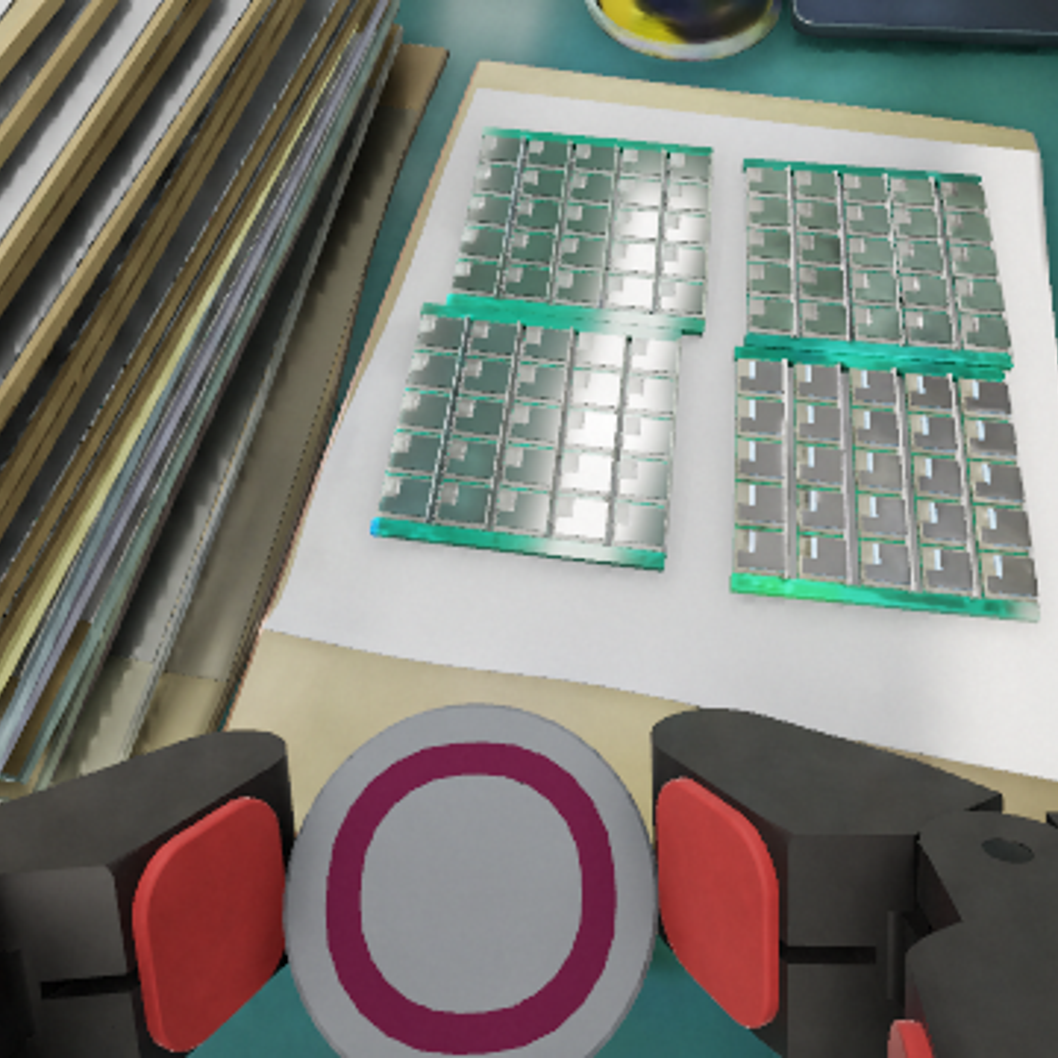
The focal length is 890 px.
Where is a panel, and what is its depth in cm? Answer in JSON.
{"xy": [930, 342], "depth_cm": 34.7}
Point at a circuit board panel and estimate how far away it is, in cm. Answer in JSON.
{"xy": [988, 442], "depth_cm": 32.6}
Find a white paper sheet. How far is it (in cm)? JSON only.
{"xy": [509, 598], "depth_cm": 30.4}
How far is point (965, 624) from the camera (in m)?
0.301
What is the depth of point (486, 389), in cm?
33.5
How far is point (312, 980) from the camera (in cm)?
14.9
